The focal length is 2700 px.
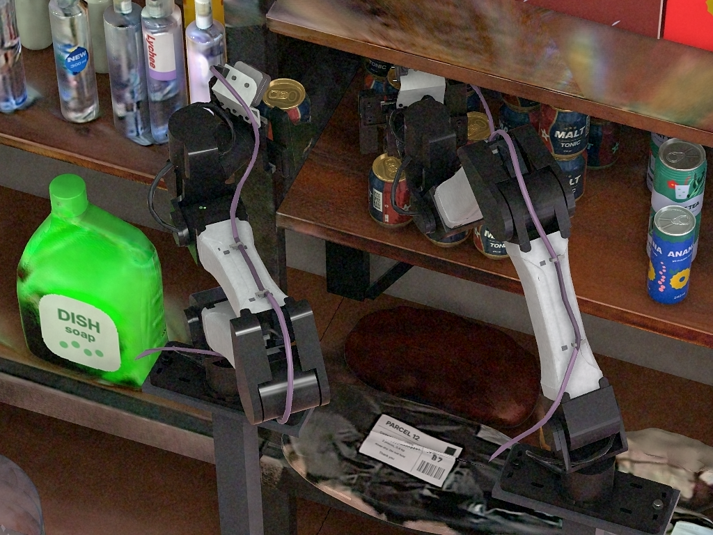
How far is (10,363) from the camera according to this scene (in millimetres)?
4046

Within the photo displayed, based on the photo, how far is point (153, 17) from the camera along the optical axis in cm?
350.7

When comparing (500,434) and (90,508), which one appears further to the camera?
(90,508)

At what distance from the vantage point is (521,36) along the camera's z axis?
3.291 metres

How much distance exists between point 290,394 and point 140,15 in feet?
2.461

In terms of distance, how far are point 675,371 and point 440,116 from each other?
874 mm

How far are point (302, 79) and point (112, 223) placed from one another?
46.6cm

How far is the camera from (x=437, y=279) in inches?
160.54

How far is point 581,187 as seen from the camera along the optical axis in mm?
3551

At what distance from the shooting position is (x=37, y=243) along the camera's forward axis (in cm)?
389.4

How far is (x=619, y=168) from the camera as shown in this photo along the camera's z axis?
362.0 centimetres

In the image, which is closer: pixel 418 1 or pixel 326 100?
pixel 418 1

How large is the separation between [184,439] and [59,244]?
0.346 metres

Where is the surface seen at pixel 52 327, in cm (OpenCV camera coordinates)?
(-44.7, 8.9, 397.1)

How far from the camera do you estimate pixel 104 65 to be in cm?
374.8

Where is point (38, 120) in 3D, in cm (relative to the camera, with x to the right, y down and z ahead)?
(-43.5, -20.2, 369.9)

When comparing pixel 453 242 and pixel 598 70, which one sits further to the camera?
pixel 453 242
